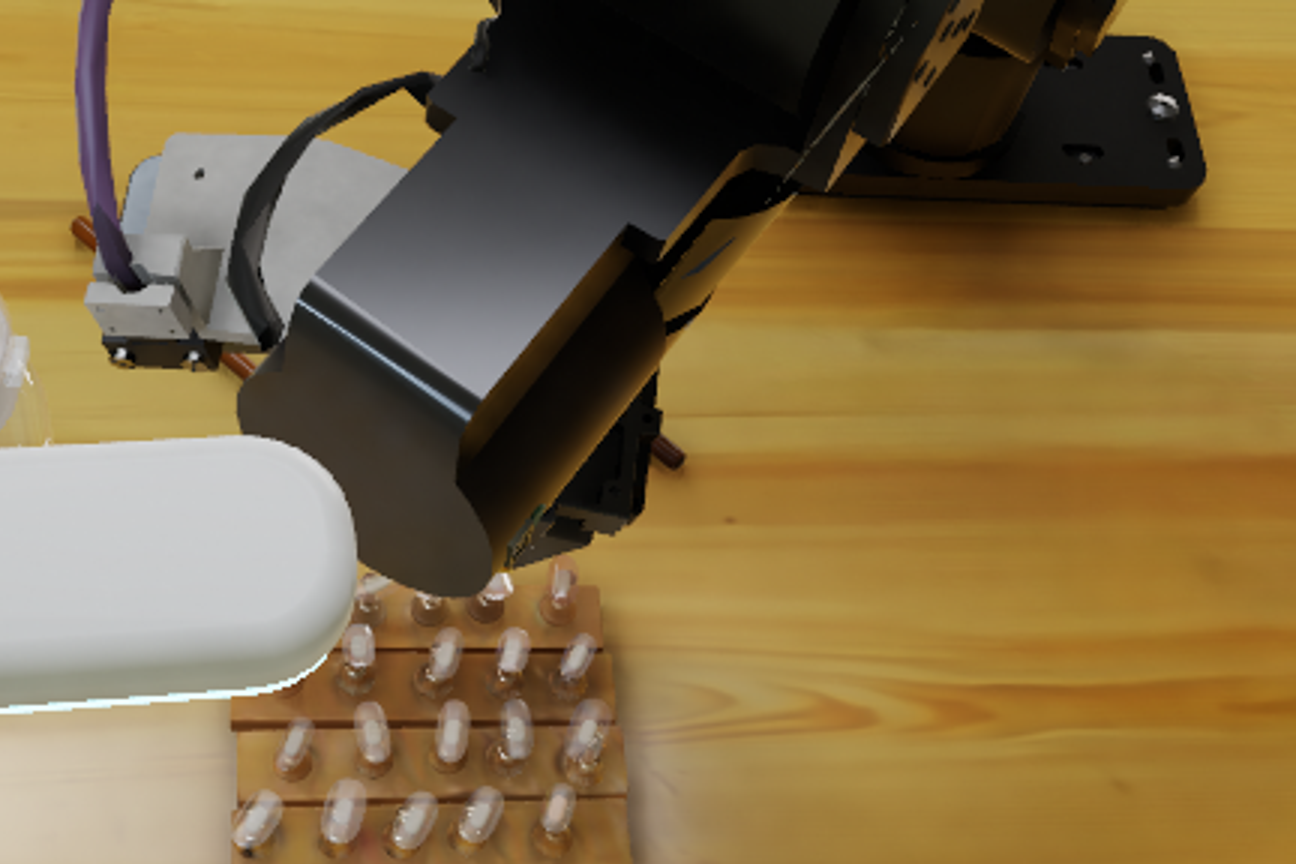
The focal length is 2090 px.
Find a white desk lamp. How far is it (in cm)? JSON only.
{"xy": [268, 556], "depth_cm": 25.4}
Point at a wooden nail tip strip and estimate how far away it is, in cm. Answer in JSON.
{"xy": [544, 847], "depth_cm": 58.6}
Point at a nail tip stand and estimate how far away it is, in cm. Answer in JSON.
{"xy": [448, 649], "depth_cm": 58.9}
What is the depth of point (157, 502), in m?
0.255
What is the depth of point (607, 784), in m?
0.602
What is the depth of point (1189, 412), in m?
0.704
